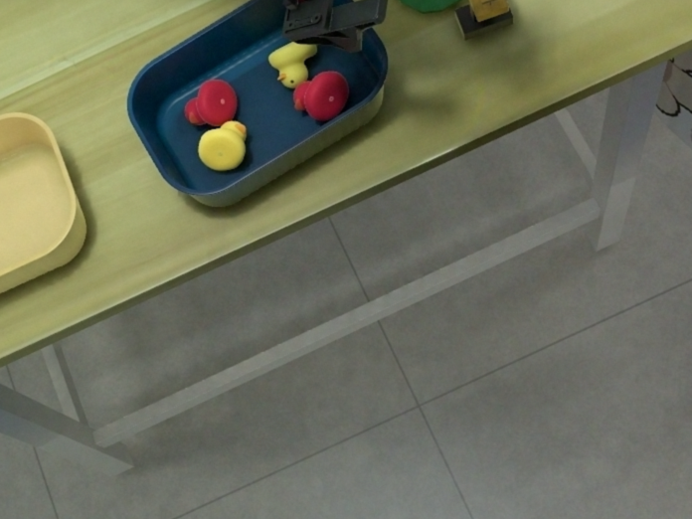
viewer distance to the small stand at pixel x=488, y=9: 104cm
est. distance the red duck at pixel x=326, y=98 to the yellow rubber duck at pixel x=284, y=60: 6cm
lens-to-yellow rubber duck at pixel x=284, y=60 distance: 109cm
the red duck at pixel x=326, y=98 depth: 107cm
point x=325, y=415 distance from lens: 177cm
